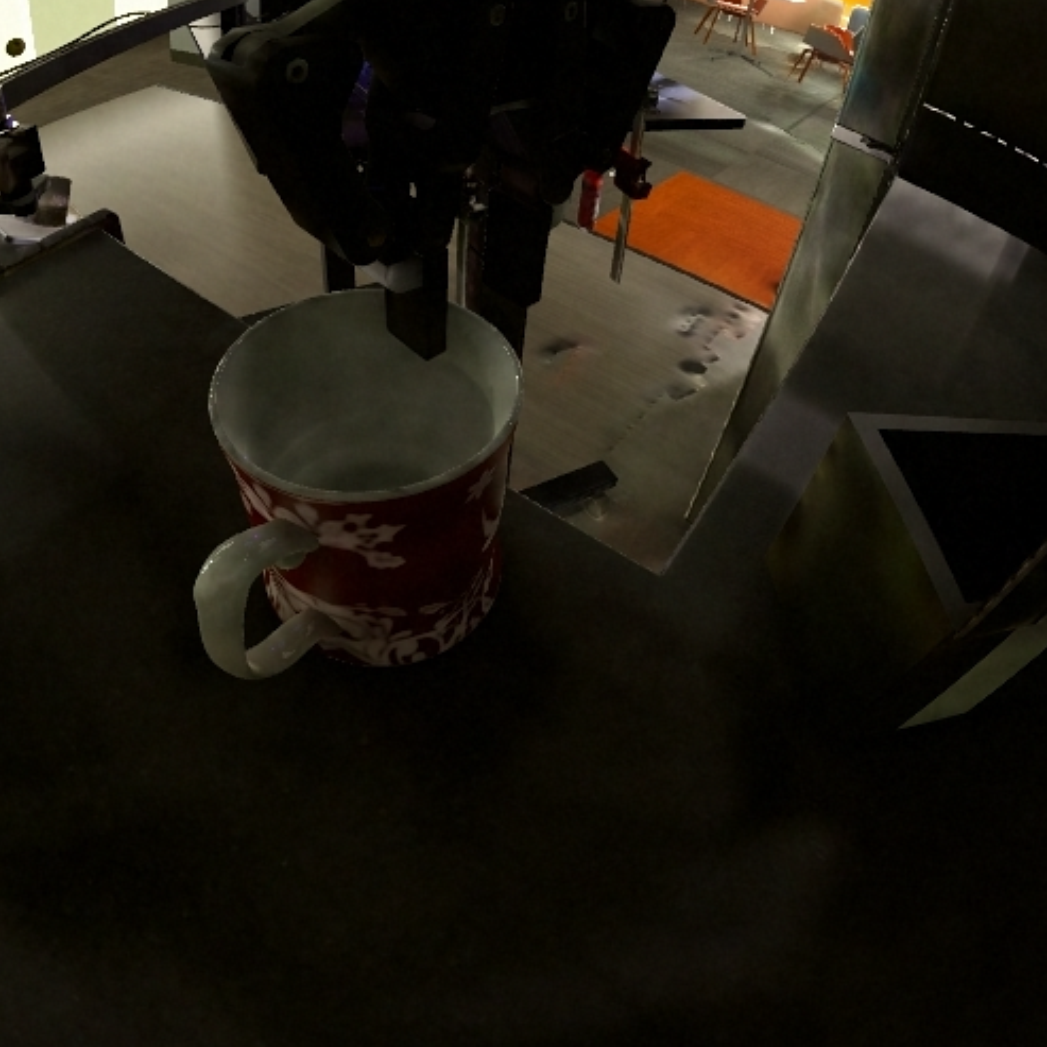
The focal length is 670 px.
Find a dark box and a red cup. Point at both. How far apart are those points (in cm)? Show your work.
Dark box: pixel (907, 572), depth ≈ 17.8 cm
Red cup: pixel (387, 563), depth ≈ 18.0 cm
Gap in the image plane ≈ 15.2 cm
Depth gap = 18.0 - 17.8 = 0.2 cm
Straight-line distance = sqrt(gap in the image plane^2 + depth gap^2) = sqrt(15.2^2 + 0.2^2) = 15.2 cm
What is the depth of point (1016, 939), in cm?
15.2
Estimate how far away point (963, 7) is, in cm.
57.2
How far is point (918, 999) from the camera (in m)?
0.141
